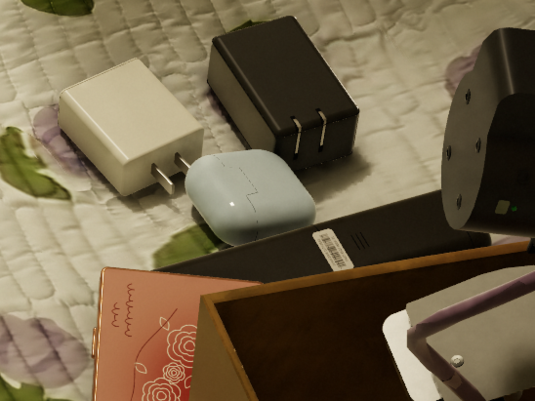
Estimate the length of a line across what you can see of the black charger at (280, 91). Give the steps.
Real size ≈ 7.3 cm
Endpoints: (238, 29), (327, 161)
Size in the image = √((327 − 238)² + (161 − 29)²) = 159 px
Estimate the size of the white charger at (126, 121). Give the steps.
Real size ≈ 5.8 cm
Endpoints: (87, 79), (173, 173)
Size in the image = √((173 − 87)² + (173 − 79)²) = 127 px
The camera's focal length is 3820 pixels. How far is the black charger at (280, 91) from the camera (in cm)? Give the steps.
Depth = focal length × real size / size in the image = 3820 × 7.3 / 159 = 175.4 cm
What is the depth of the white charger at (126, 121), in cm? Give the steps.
Depth = focal length × real size / size in the image = 3820 × 5.8 / 127 = 174.5 cm
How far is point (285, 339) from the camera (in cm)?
148.3
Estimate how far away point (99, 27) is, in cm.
176.3
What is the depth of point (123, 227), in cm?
168.2
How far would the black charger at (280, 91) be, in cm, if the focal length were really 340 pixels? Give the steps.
Depth = focal length × real size / size in the image = 340 × 7.3 / 159 = 15.6 cm
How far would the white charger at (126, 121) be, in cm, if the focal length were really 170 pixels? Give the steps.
Depth = focal length × real size / size in the image = 170 × 5.8 / 127 = 7.8 cm
